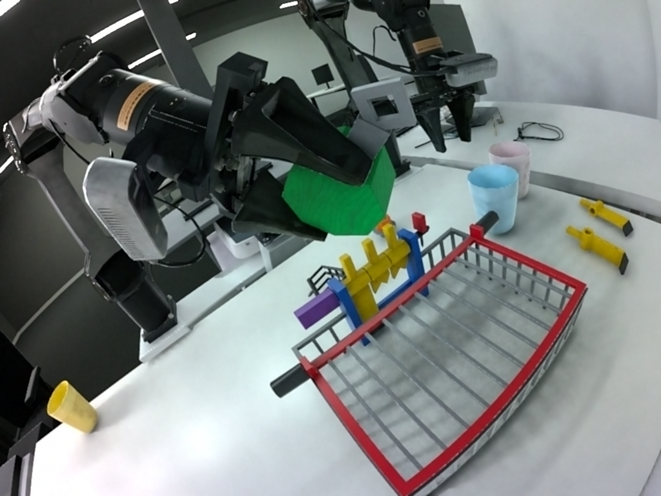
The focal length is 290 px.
### How far away does the yellow cup @ [72, 406] sit from the point where this was shot?
29.6 centimeters

### Which is closest to the camera between the green octagonal block @ [363, 202] and pixel [378, 109]?
the green octagonal block @ [363, 202]

### Distance of pixel [252, 330] from camera < 20 centimeters? (yes/no)
no

### I want the one farther from the camera, pixel [378, 272] or pixel [511, 462].
pixel [378, 272]

### Estimate the camera's range to pixel [229, 371].
35.8 centimeters

### Please estimate how far pixel [511, 462] lies from the yellow cup @ [72, 406].
61.0 centimeters

